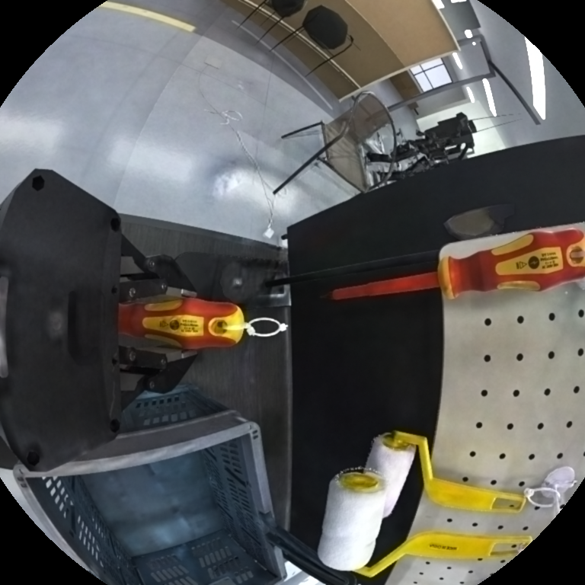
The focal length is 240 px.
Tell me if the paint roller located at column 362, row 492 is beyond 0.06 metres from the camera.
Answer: yes
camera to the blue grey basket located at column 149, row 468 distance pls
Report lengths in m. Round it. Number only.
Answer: 0.21
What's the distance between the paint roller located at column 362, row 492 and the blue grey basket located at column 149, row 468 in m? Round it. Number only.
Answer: 0.27
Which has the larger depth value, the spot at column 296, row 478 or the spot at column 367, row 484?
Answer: spot at column 296, row 478
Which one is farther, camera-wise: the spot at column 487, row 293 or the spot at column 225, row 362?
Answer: spot at column 225, row 362
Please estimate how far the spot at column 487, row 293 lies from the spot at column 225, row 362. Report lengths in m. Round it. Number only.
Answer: 0.32
